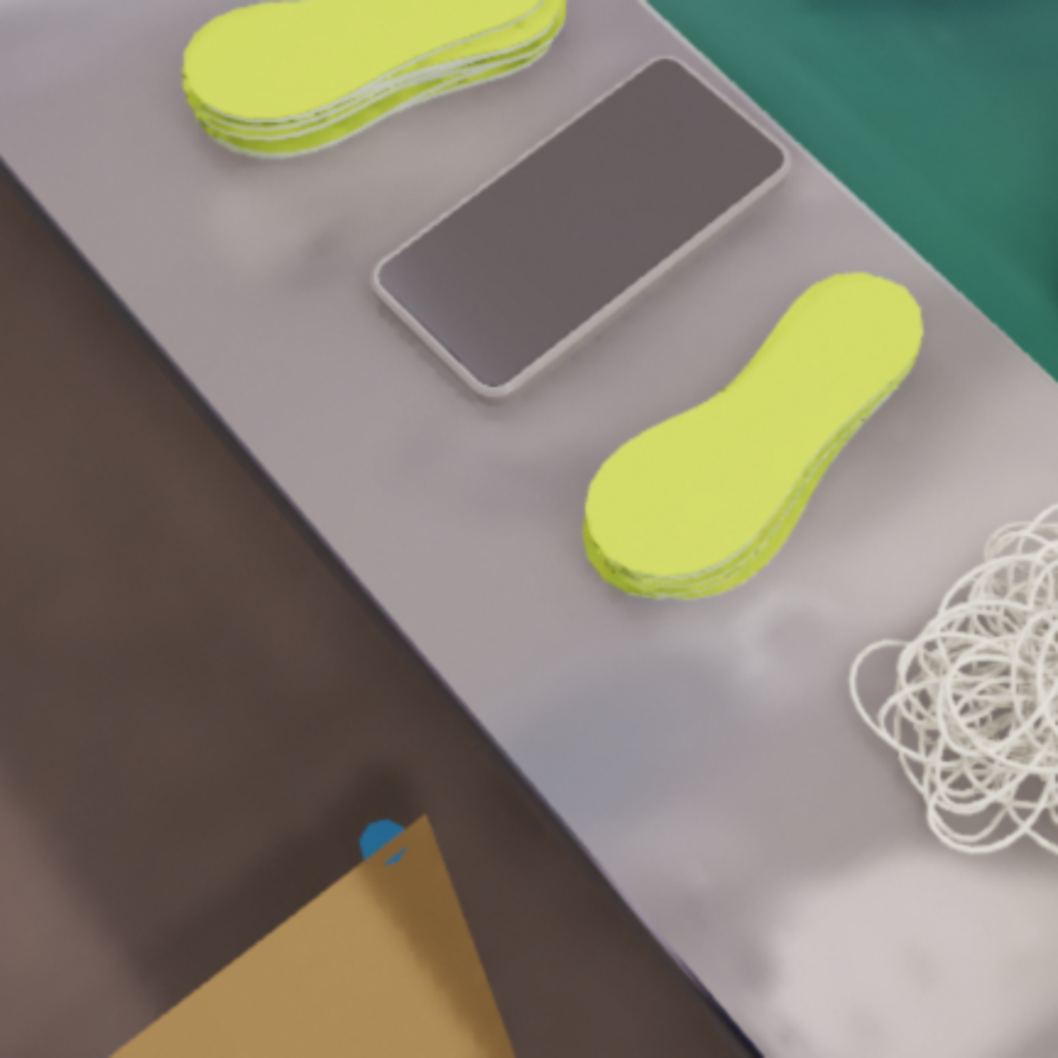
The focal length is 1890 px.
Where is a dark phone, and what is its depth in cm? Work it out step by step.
Pixel: (495, 304)
Edges: (423, 349), (734, 105)
Apparent size = √((734 - 423)² + (349 - 105)²) = 395 px
Real size ≈ 16.0 cm
Depth = focal length × real size / apparent size = 1890 × 16.0 / 395 = 76.6 cm
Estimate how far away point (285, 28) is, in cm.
74.7
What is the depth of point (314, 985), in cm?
82.2
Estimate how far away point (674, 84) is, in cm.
74.9
